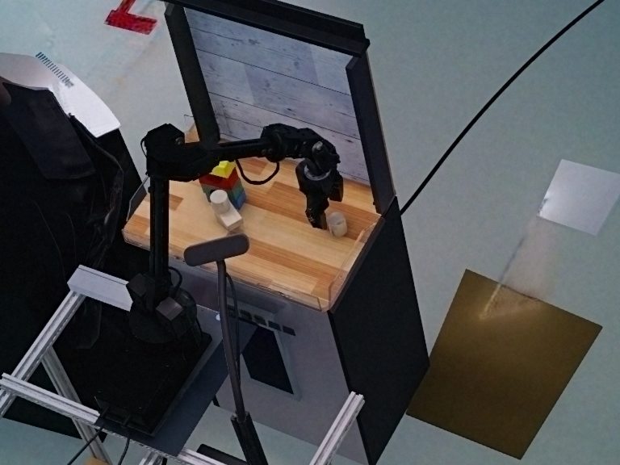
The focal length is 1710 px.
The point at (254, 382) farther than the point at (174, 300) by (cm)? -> Roughly 52 centimetres.
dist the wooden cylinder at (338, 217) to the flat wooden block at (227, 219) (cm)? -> Roughly 18 centimetres.
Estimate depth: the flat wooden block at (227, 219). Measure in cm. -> Roughly 276 centimetres.
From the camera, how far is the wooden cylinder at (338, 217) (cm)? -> Roughly 275 centimetres.
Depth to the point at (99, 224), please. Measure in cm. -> Roughly 299 centimetres.
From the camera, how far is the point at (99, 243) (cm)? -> Roughly 299 centimetres.
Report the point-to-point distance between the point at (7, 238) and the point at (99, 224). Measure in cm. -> Roughly 16 centimetres.
